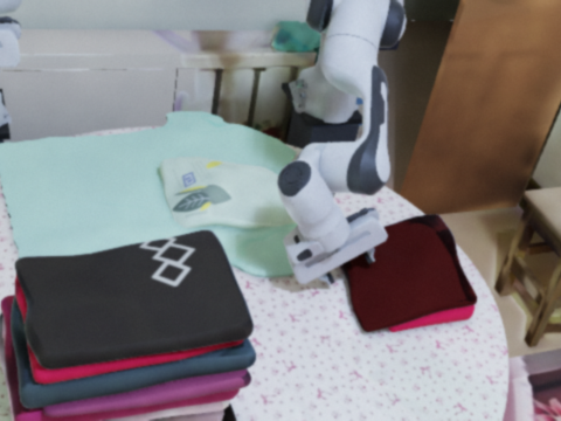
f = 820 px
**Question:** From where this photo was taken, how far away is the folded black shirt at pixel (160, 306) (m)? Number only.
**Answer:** 1.23

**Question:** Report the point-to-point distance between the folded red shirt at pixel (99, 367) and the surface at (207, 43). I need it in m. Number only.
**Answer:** 1.33

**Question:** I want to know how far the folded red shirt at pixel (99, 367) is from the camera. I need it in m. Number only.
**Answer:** 1.16

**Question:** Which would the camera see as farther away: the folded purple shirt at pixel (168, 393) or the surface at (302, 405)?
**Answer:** surface at (302, 405)

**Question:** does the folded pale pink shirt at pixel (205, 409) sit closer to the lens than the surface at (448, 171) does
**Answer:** yes

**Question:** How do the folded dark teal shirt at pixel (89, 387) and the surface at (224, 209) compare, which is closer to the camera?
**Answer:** folded dark teal shirt at pixel (89, 387)

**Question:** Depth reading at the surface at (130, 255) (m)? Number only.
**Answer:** 1.33

